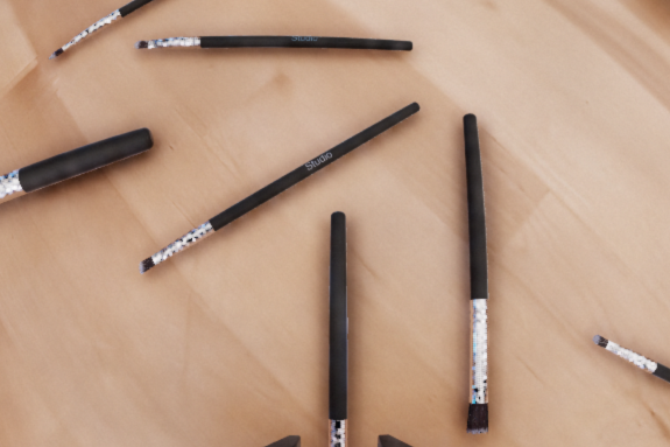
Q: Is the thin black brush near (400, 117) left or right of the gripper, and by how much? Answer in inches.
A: 1.1 in right
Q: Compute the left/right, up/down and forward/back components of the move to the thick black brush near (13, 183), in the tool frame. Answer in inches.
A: 6.2 in left; 3.4 in up; 1.8 in forward
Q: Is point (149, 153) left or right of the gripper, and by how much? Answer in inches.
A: 3.5 in left
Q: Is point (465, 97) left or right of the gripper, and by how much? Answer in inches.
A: 2.4 in right
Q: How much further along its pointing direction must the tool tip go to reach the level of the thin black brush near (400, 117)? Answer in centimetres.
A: Around 6.6 cm
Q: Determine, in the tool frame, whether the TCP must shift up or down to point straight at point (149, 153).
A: Up
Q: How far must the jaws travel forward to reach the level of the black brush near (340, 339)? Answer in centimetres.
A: Around 3.2 cm
